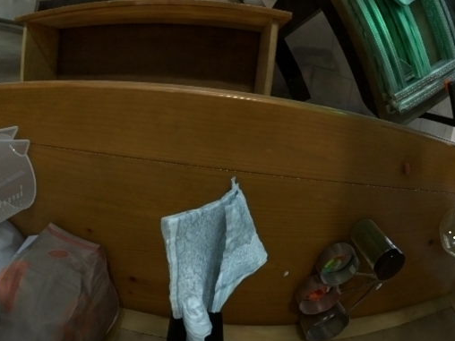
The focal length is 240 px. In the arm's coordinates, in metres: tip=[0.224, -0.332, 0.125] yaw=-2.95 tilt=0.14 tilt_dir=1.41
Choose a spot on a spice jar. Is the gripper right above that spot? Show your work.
Spice jar: at (373, 250)
Spot straight below the gripper: (213, 168)
Gap right in the image ≈ 0.203 m
Gap up in the image ≈ -0.085 m
Image right, in the arm's axes = (cos(yaw), sin(yaw)) = (cos(-2.95), sin(-2.95)) = (-0.982, -0.190)
Image up, in the arm's axes = (-sin(yaw), cos(yaw)) = (0.190, -0.982)
Move = gap right * image right + gap up * image up = 0.203 * (-0.982, -0.190) + (-0.085) * (0.190, -0.982) = (-0.215, 0.045) m
New position = tip + move = (0.224, -0.332) + (-0.215, 0.045) = (0.009, -0.287) m
Distance to move = sqrt((-0.215)^2 + 0.045^2) = 0.220 m
Lined up (within 0.02 m)? 0.220 >= 0.02, so no
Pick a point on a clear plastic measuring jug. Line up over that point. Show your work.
Clear plastic measuring jug: at (4, 181)
Spot straight below the gripper: (213, 168)
Gap right in the image ≈ -0.273 m
Gap up in the image ≈ -0.005 m
Image right, in the arm's axes = (cos(yaw), sin(yaw)) = (cos(-2.95), sin(-2.95)) = (-0.982, -0.190)
Image up, in the arm's axes = (-sin(yaw), cos(yaw)) = (0.190, -0.982)
Move = gap right * image right + gap up * image up = -0.273 * (-0.982, -0.190) + (-0.005) * (0.190, -0.982) = (0.267, 0.057) m
New position = tip + move = (0.224, -0.332) + (0.267, 0.057) = (0.491, -0.275) m
Distance to move = sqrt(0.267^2 + 0.057^2) = 0.273 m
Lined up before moving (within 0.02 m)? 0.273 >= 0.02, so no
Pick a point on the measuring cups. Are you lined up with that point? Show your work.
Measuring cups: at (333, 328)
Spot straight below the gripper: (213, 168)
Gap right in the image ≈ 0.232 m
Gap up in the image ≈ -0.312 m
Image right, in the arm's axes = (cos(yaw), sin(yaw)) = (cos(-2.95), sin(-2.95)) = (-0.982, -0.190)
Image up, in the arm's axes = (-sin(yaw), cos(yaw)) = (0.190, -0.982)
Move = gap right * image right + gap up * image up = 0.232 * (-0.982, -0.190) + (-0.312) * (0.190, -0.982) = (-0.287, 0.262) m
New position = tip + move = (0.224, -0.332) + (-0.287, 0.262) = (-0.063, -0.070) m
Distance to move = sqrt((-0.287)^2 + 0.262^2) = 0.389 m
Lined up (within 0.02 m)? 0.389 >= 0.02, so no
